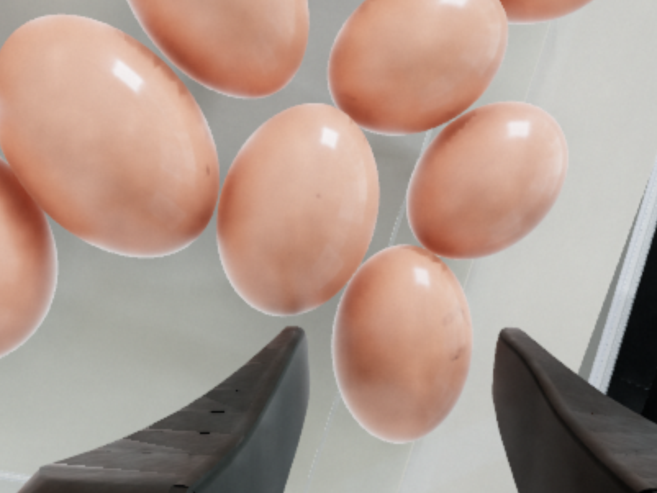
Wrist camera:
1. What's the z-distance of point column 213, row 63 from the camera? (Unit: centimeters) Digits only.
11
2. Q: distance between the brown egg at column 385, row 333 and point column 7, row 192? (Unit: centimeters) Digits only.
9
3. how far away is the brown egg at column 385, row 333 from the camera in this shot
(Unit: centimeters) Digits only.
12
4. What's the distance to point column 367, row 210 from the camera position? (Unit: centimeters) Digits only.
12
